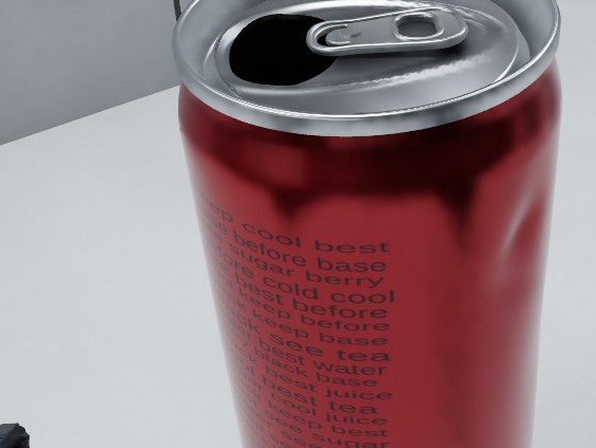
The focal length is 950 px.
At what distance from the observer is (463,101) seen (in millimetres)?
115

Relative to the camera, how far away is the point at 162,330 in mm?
301

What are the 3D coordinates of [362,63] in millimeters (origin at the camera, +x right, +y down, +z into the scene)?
(9, -22, 132)

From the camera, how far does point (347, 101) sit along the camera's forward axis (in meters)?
0.125

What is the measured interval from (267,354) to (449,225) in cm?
3.8

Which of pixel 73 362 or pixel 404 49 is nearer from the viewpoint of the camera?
pixel 404 49

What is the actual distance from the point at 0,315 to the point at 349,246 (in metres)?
0.217

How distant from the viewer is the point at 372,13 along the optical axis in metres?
0.144

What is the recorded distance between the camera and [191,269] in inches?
12.70

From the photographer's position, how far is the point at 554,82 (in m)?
0.131

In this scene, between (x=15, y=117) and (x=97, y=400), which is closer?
(x=97, y=400)

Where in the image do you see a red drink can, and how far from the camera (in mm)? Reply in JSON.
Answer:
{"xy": [379, 134], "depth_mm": 116}

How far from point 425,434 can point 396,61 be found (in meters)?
0.058

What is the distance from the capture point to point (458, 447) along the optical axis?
153 mm

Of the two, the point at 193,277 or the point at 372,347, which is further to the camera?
the point at 193,277

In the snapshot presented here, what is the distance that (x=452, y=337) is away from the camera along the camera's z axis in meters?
0.137

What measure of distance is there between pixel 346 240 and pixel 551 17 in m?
0.042

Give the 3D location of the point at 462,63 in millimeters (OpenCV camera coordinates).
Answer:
(22, -22, 129)
